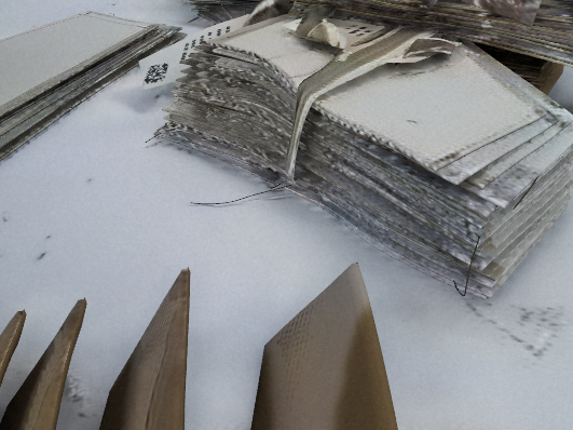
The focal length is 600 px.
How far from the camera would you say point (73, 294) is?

24.7cm

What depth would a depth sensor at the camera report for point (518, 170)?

21.6cm

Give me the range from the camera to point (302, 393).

18.0cm

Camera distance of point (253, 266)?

25.2cm

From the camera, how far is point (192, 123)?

31.9cm

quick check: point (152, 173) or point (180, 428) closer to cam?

point (180, 428)

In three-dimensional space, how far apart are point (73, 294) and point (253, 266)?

7.4cm

